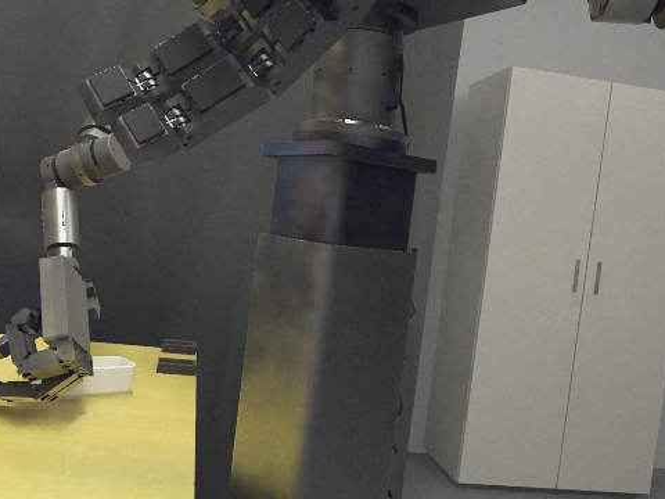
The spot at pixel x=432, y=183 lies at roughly 209 centimeters from the camera.
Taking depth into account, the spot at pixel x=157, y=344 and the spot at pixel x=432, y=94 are 110 centimeters apart.
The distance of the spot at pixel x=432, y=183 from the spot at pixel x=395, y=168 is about 136 centimeters.
